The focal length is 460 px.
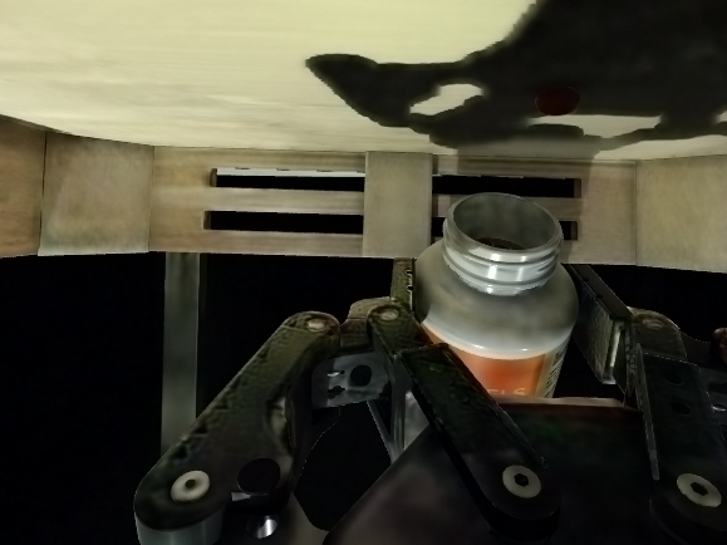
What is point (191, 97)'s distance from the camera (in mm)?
122

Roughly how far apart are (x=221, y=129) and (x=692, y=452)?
0.16 m

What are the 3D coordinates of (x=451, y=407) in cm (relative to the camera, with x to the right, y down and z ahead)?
(1.6, 2.2, 8.5)

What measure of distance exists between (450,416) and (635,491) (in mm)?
31

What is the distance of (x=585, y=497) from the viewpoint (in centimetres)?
7.6

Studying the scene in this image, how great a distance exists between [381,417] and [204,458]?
1.92 inches

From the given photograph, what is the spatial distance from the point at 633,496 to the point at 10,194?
8.18 inches

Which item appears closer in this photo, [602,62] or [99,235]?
[602,62]

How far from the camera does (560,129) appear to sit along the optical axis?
143 mm

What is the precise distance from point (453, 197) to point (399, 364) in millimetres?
128

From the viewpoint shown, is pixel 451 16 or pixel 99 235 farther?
pixel 99 235

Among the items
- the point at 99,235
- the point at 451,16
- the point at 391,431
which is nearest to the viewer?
the point at 451,16

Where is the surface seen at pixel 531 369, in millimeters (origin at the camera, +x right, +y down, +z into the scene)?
(52, 27, 142)

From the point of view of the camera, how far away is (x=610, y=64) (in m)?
0.08

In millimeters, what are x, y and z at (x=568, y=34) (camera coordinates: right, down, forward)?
(34, -40, 69)

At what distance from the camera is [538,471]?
0.238 ft

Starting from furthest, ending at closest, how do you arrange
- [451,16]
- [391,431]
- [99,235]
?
[99,235]
[391,431]
[451,16]

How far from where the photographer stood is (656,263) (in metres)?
0.20

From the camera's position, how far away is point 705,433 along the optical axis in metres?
0.08

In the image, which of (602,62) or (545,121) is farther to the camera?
(545,121)

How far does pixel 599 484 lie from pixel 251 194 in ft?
0.59

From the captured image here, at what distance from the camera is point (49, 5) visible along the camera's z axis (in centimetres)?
6.9

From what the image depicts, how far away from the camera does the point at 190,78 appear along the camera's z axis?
10.5 centimetres
